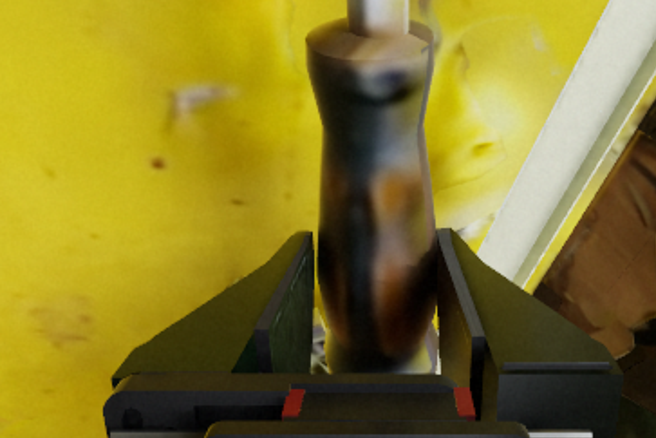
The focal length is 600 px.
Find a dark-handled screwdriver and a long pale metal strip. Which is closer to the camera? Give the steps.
Dark-handled screwdriver: at (384, 257), depth ≈ 16.1 cm
Long pale metal strip: at (519, 227), depth ≈ 28.7 cm
Compare the depths: 16.1 < 28.7
Closer: dark-handled screwdriver
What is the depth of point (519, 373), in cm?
10.6
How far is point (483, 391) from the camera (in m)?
0.121
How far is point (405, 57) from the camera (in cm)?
13.2
